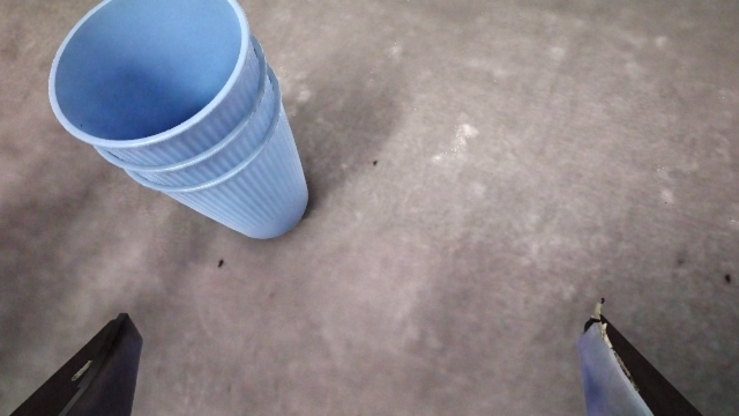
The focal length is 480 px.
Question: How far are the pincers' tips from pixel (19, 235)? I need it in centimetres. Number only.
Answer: 34.2

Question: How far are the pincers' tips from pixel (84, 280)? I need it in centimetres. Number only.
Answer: 28.7

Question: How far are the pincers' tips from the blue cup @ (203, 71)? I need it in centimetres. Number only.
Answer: 19.5

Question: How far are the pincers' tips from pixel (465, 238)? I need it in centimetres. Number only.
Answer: 20.2

